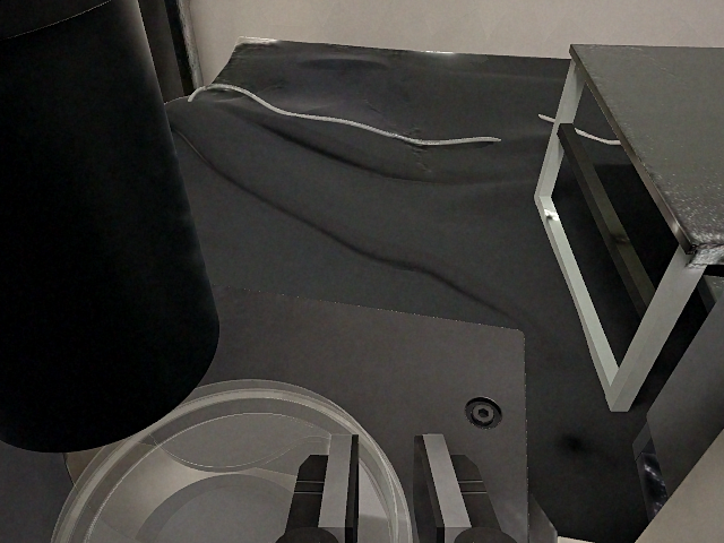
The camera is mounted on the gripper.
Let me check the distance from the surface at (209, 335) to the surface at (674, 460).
approximately 17.1 cm
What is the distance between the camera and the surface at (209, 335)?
approximately 10.8 cm
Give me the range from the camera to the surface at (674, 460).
approximately 20.0 cm
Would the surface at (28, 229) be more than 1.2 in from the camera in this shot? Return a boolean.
true
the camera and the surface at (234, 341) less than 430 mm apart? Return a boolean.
true
